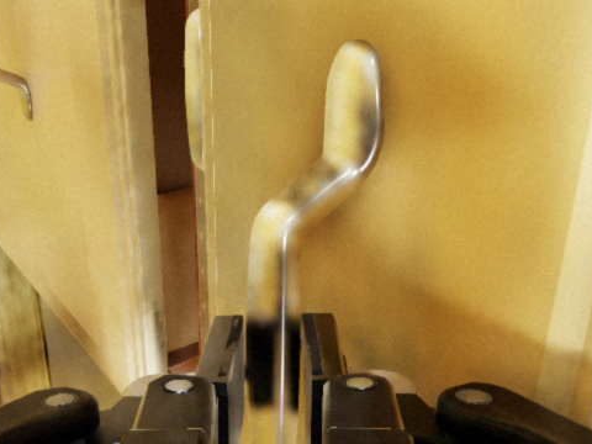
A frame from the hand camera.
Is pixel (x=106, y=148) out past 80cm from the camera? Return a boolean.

false

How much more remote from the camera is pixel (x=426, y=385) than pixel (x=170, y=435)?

5.3cm

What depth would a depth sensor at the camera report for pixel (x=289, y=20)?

16.1cm

